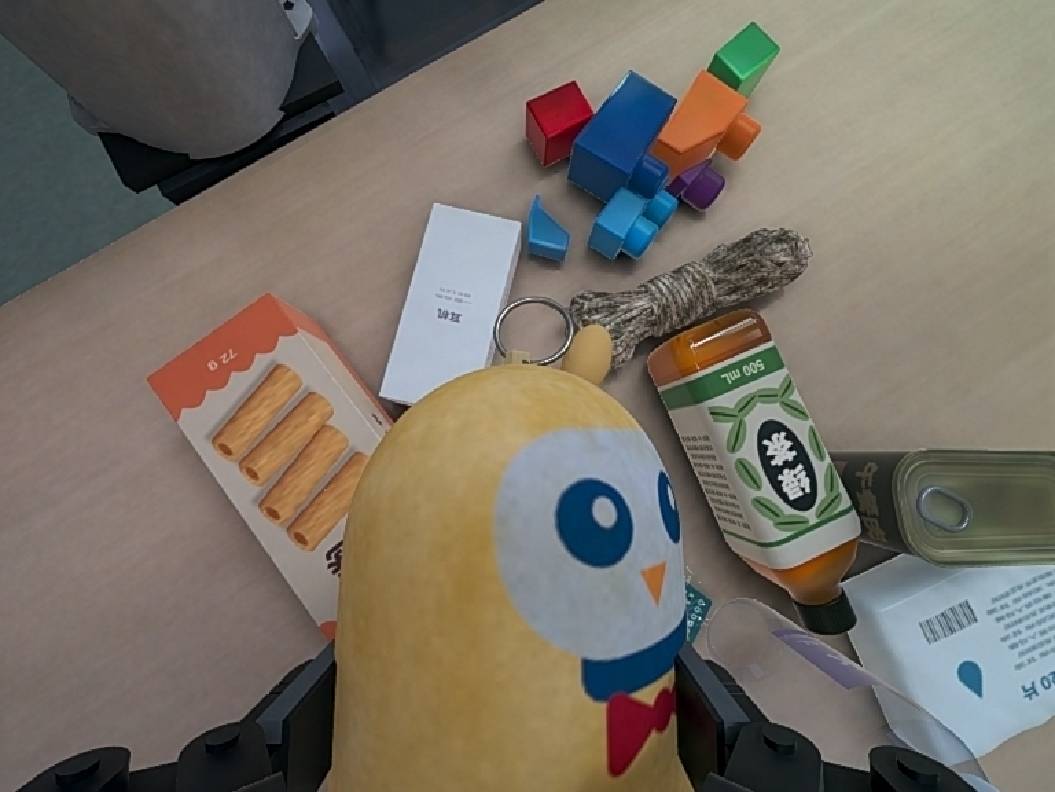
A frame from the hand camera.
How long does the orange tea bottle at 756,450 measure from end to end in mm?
176 millimeters
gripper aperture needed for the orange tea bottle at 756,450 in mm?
75 millimeters
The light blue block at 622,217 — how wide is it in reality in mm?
38 millimeters
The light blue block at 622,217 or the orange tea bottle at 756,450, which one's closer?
the orange tea bottle
